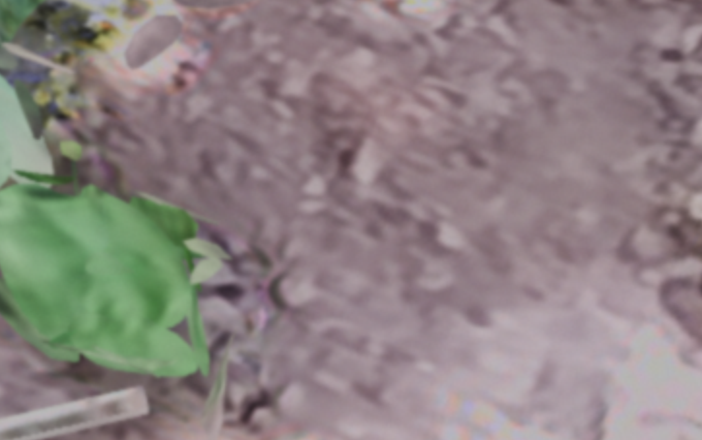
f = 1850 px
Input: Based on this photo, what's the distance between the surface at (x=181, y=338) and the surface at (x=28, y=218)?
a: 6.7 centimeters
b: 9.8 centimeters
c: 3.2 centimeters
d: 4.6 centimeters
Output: b
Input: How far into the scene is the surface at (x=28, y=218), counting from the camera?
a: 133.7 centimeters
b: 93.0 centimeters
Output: b
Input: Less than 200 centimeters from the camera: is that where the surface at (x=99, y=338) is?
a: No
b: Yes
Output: b
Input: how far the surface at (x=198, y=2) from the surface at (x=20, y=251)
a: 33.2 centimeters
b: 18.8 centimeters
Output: b
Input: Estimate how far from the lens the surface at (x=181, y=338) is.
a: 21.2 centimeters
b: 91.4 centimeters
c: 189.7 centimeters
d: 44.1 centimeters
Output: b
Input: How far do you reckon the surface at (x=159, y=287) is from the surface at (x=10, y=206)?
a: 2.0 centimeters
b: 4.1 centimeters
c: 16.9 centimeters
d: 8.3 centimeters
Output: d
